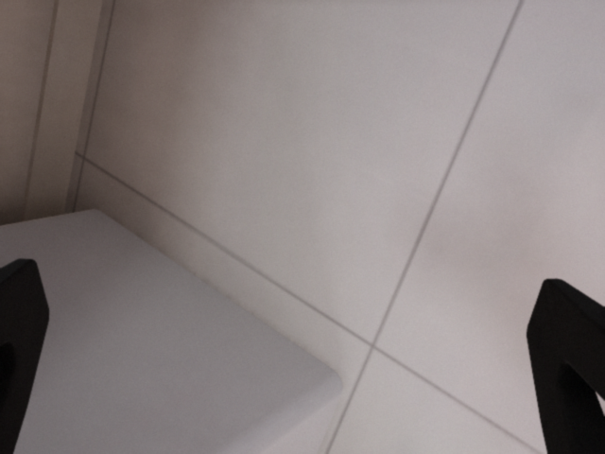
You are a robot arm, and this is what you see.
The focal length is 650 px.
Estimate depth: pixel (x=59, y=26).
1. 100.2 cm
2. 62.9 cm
1. 100.2 cm
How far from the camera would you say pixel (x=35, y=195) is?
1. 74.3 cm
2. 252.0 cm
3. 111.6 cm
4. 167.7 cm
3. 111.6 cm
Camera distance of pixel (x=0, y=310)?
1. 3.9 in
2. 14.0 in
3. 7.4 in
1. 3.9 in
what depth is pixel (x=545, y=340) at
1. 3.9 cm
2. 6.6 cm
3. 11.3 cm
3. 11.3 cm
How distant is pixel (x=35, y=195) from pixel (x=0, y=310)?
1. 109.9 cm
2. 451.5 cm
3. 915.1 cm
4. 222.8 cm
1. 109.9 cm
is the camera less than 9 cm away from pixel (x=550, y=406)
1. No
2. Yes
1. No
